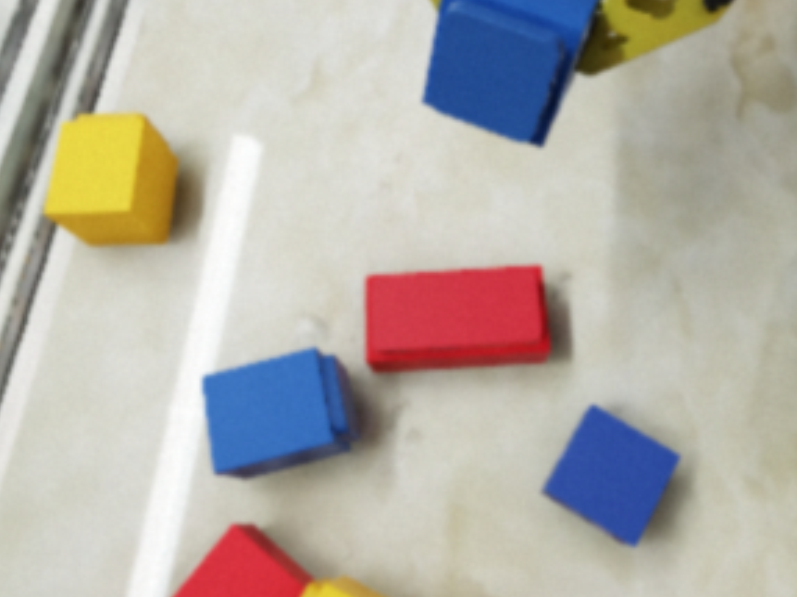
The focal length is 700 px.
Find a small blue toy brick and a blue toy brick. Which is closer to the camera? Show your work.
Small blue toy brick: pixel (606, 456), depth ≈ 22.1 cm
Blue toy brick: pixel (501, 62), depth ≈ 15.1 cm
Compare the depths: 15.1 < 22.1
Closer to the camera: blue toy brick
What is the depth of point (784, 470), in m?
0.241
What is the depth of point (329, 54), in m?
0.308
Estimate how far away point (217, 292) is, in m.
0.271
